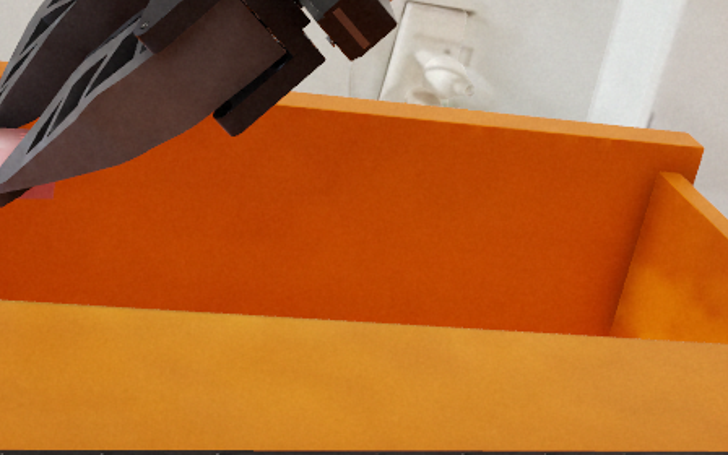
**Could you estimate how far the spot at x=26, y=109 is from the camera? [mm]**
544 mm

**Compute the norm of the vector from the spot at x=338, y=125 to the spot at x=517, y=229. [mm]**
87 mm

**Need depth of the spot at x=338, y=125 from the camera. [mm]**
692 mm

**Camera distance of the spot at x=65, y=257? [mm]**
683 mm

